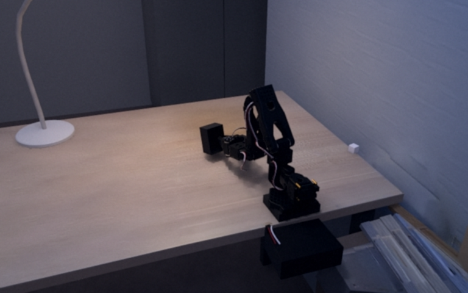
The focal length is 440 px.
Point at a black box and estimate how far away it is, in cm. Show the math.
Position in the image: (212, 145)
Opposite edges: (210, 123), (215, 153)
Span in the image = sqrt((215 - 210)^2 + (153 - 123)^2) = 30 px
True span: about 7.8 cm
Distance = focal length * true span / span in the image = 440 * 7.8 / 30 = 114.4 cm
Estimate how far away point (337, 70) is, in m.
1.329
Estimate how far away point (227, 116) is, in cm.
139.9
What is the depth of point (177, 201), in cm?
98.9
